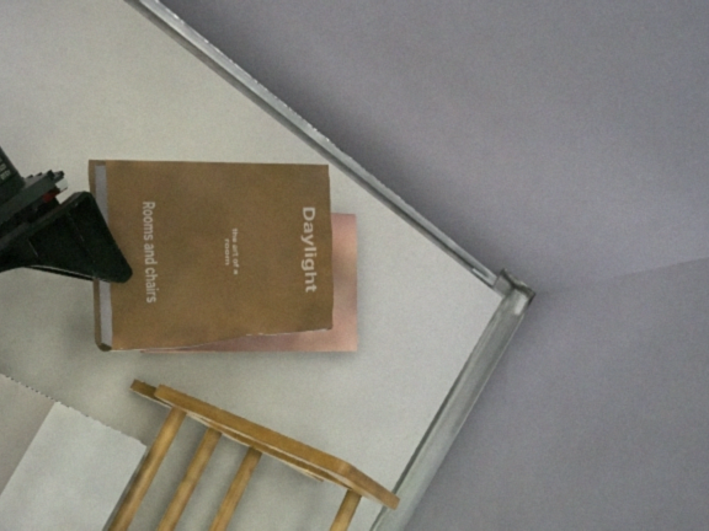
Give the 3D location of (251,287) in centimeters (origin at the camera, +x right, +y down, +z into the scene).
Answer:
(-8.9, 1.9, 79.3)

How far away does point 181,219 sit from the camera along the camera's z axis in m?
0.755

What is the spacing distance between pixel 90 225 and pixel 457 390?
50.2 cm

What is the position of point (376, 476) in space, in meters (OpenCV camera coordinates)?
(0.023, 0.229, 0.989)

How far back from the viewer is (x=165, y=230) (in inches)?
29.42

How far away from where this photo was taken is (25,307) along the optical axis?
2.901ft

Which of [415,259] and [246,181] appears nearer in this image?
[246,181]

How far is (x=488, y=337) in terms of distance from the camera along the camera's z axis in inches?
42.21

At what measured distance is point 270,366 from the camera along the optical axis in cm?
96.2

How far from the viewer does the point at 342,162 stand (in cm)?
105.5

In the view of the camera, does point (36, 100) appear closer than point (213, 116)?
Yes

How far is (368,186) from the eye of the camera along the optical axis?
1040mm

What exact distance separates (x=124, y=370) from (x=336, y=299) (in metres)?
0.223

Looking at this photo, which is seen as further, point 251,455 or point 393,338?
point 393,338

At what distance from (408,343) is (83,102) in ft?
1.400

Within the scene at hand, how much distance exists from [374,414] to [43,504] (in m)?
0.364

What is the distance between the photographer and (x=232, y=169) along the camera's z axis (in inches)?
30.81
